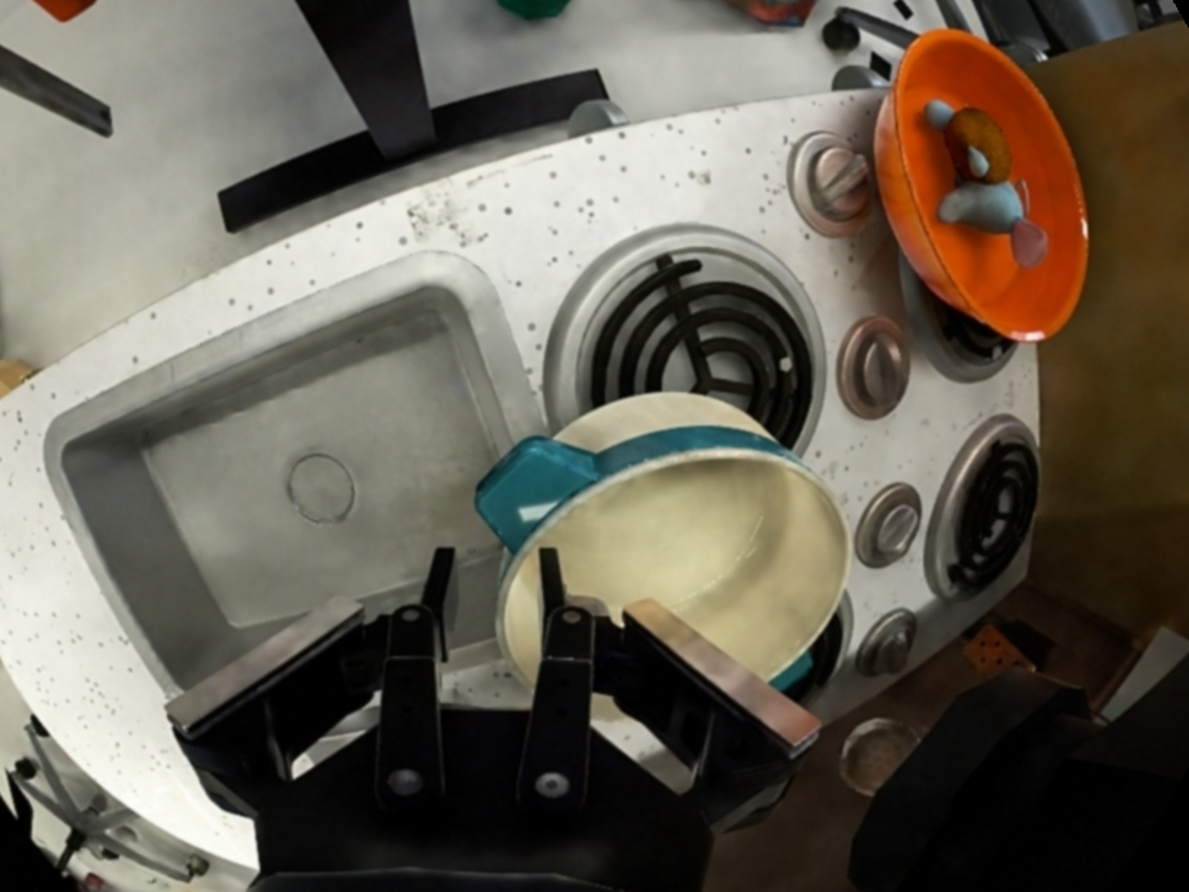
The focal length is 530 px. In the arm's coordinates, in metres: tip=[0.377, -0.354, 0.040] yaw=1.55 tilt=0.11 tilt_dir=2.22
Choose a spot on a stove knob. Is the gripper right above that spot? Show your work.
Stove knob: at (836, 199)
Where the gripper would land: (486, 472)
Offset right in the image ≈ 0.155 m
Offset up in the image ≈ 0.143 m
Image right, in the arm's axes = (cos(yaw), sin(yaw)) = (cos(1.55), sin(1.55)) = (0.021, 1.000)
Image up, in the arm's axes = (-sin(yaw), cos(yaw)) = (-1.000, 0.021)
Move = offset right * image right + offset up * image up = 0.155 * (0.021, 1.000) + 0.143 * (-1.000, 0.021) = (-0.140, 0.158) m
Target = tip + move = (0.377, -0.354) + (-0.140, 0.158) = (0.237, -0.196) m
Distance to move = sqrt((-0.140)^2 + 0.158^2) = 0.211 m
Lined up (within 0.02 m)? 0.211 >= 0.02, so no
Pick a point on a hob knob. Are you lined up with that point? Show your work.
Hob knob: at (876, 372)
Where the gripper would land: (486, 472)
Offset right in the image ≈ 0.186 m
Offset up in the image ≈ 0.064 m
Image right, in the arm's axes = (cos(yaw), sin(yaw)) = (cos(1.55), sin(1.55)) = (0.021, 1.000)
Image up, in the arm's axes = (-sin(yaw), cos(yaw)) = (-1.000, 0.021)
Move = offset right * image right + offset up * image up = 0.186 * (0.021, 1.000) + 0.064 * (-1.000, 0.021) = (-0.060, 0.187) m
Target = tip + move = (0.377, -0.354) + (-0.060, 0.187) = (0.317, -0.167) m
Distance to move = sqrt((-0.060)^2 + 0.187^2) = 0.196 m
Lined up (within 0.02 m)? 0.196 >= 0.02, so no
